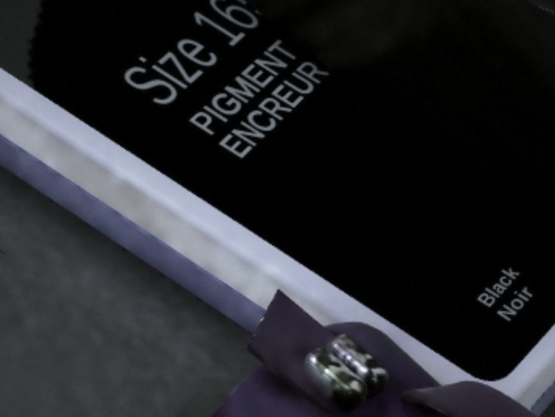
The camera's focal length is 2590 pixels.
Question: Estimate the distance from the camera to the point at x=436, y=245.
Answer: About 37.3 cm.

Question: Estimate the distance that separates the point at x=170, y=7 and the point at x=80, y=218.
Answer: Looks like 3.6 cm.

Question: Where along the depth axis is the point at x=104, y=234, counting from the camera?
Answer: The point at x=104, y=234 sits about 38.9 cm away.

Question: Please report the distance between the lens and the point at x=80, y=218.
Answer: I'd say 39.3 cm.

